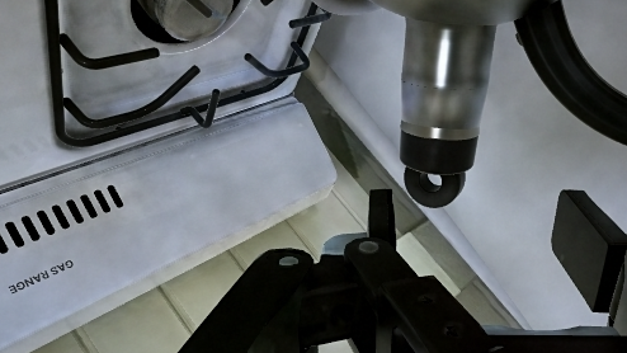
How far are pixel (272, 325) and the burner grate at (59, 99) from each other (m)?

0.334

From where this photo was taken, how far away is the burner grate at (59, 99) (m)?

0.377

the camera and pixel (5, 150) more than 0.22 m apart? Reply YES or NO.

YES.

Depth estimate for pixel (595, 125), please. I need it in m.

0.195

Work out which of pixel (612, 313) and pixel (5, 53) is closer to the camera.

pixel (612, 313)

